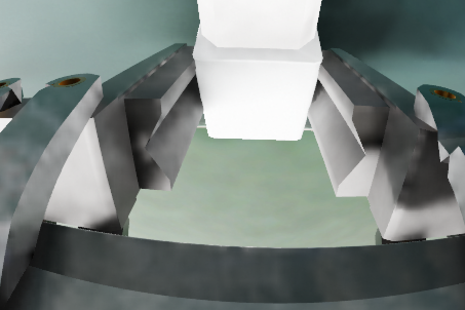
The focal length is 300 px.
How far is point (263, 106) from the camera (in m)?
0.100
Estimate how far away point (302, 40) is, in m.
0.083
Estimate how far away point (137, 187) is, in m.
0.062
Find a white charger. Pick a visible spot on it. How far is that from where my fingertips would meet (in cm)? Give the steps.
Where the fingertips would meet: pixel (256, 75), depth: about 10.8 cm
White charger: pixel (242, 70), depth: about 8.6 cm
Ahead = object depth - fingertip depth = 8.6 - 10.8 = -2.2 cm
Right of the fingertips: about -0.5 cm
Down from the fingertips: about 0.3 cm
Straight-line distance = sqrt(ahead^2 + right^2 + down^2) = sqrt((-2.2)^2 + (-0.5)^2 + 0.3^2) = 2.3 cm
